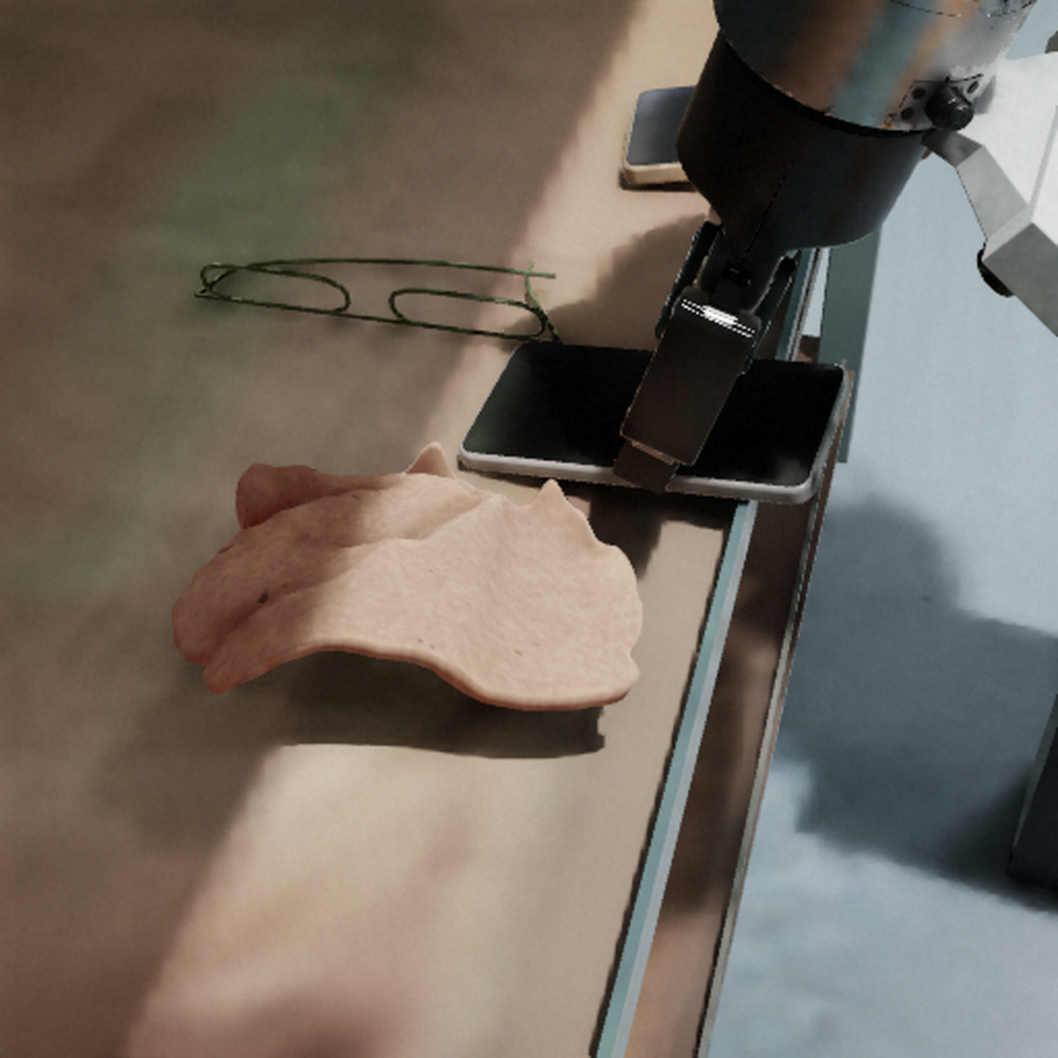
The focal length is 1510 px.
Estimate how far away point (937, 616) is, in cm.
135.1
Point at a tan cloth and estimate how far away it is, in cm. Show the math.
Position in the image: (480, 610)
Opposite edges: (209, 562), (636, 584)
Apparent span = sqrt((636 - 209)**2 + (584 - 562)**2) = 428 px
True span ~ 13.9 cm
Distance = focal length * true span / apparent span = 1510 * 13.9 / 428 = 49.0 cm
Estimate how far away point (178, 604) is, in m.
0.486
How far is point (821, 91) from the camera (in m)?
0.428
